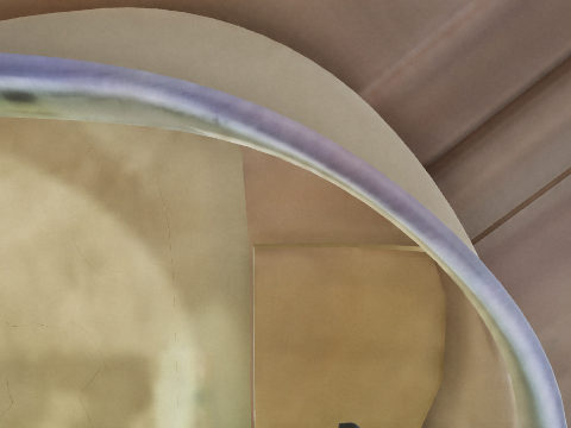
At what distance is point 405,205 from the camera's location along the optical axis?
8.0cm

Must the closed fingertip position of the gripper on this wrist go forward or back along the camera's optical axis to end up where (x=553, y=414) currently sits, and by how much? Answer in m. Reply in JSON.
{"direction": "back", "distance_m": 0.020}

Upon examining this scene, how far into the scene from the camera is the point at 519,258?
14.8 centimetres

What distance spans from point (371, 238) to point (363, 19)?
48mm

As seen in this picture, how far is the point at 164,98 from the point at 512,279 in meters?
0.10

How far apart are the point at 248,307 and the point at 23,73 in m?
0.09

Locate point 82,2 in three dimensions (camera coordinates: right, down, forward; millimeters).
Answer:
(-42, -44, 132)

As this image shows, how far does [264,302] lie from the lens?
146 mm

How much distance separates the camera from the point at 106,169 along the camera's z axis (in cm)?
13.7

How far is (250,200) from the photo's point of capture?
5.61 inches

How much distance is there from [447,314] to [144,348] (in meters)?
0.07

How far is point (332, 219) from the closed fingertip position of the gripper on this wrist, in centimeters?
5.5

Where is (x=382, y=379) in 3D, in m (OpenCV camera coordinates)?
(0.023, 0.039, 0.151)

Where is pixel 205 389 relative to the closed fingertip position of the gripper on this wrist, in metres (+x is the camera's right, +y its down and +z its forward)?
(-0.016, 0.001, 0.046)

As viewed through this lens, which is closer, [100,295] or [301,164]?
[301,164]

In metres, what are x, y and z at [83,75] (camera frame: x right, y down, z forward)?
(-0.024, -0.016, 0.074)

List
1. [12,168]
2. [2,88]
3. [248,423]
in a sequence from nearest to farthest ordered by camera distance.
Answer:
[2,88] → [12,168] → [248,423]

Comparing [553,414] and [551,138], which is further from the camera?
[551,138]

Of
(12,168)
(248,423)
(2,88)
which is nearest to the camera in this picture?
(2,88)

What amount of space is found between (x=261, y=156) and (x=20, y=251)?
5.7 cm

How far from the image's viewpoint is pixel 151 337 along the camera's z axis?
0.15 meters

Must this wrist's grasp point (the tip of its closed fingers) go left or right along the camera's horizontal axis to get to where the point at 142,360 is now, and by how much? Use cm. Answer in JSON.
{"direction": "left", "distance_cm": 3.1}

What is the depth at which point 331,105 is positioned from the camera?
10.1 cm

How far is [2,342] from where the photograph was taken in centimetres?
14.6

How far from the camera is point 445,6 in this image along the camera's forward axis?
0.13 metres

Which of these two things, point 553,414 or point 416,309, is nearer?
point 553,414
